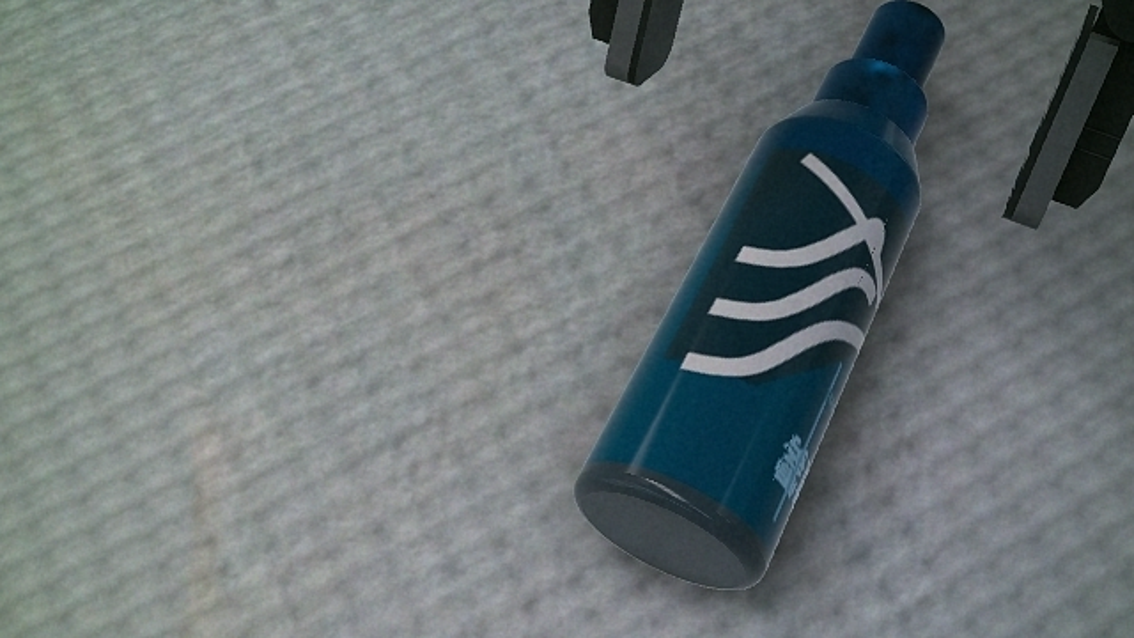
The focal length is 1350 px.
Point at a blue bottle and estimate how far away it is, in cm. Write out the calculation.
Location: (755, 389)
Endpoints: (703, 244), (869, 327)
Size in the image = sqrt((869 - 703)^2 + (327 - 244)^2) = 186 px
True size ≈ 3.9 cm
Depth = focal length * true size / size in the image = 1350 * 3.9 / 186 = 28.3 cm
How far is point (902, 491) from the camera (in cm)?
29.7
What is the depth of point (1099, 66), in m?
0.230
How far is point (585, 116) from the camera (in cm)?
35.0
